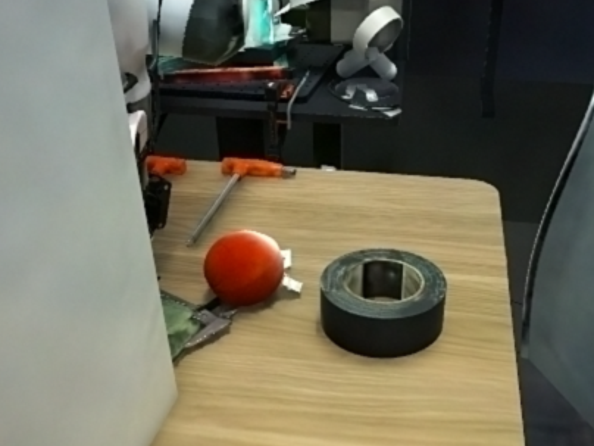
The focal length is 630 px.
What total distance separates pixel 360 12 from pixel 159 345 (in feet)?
2.36

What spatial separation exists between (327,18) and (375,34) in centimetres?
9.0

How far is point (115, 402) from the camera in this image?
1.509 feet

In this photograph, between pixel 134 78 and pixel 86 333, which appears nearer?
pixel 86 333

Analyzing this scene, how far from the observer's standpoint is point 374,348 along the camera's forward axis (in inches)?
23.25

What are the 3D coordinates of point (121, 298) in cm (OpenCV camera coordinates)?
(-12.2, 5.3, 45.7)

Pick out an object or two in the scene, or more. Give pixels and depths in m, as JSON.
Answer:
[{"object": "headset", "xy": [343, 2], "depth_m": 1.043}, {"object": "black duct tape roll", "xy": [362, 273], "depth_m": 0.664}, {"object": "orange-handled hex key", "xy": [241, 165], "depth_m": 0.972}, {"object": "orange bar", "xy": [269, 72], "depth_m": 1.067}, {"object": "hand controller", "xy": [363, 33], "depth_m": 1.028}]

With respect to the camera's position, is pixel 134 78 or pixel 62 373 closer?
pixel 62 373

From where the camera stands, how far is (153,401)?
52.0cm

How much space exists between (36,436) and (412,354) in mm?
343

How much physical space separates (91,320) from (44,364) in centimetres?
5.0

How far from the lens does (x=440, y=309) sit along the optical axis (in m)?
0.60

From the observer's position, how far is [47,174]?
0.37 metres

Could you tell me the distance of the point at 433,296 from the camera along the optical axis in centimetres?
59.9

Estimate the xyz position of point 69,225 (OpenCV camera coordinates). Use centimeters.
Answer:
(-13.4, 0.2, 39.2)

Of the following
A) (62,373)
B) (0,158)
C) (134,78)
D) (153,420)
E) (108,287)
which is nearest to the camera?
(0,158)

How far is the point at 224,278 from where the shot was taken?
25.67 inches

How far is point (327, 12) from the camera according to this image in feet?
3.46
